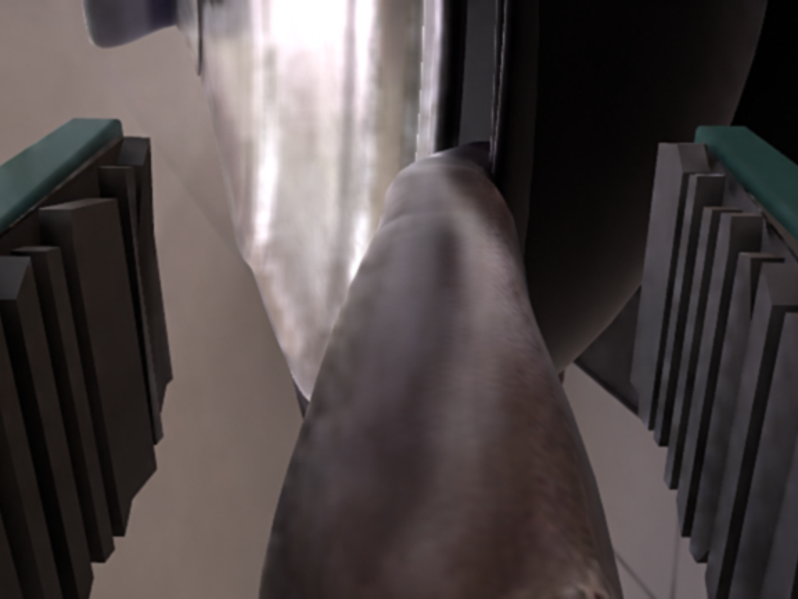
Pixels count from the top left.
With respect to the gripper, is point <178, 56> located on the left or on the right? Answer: Left
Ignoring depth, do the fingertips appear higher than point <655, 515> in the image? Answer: Yes
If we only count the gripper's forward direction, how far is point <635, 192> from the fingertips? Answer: ~7.8 cm
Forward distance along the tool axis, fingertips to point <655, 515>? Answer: ~30.1 cm
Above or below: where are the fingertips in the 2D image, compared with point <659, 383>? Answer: Above
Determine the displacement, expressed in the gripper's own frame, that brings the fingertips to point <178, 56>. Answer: 10.7 cm to the left / 4.9 cm down / 33.1 cm forward
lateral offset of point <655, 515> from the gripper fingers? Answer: 11.9 cm to the right
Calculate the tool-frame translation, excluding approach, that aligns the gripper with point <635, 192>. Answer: 3.8 cm to the right / 2.1 cm down
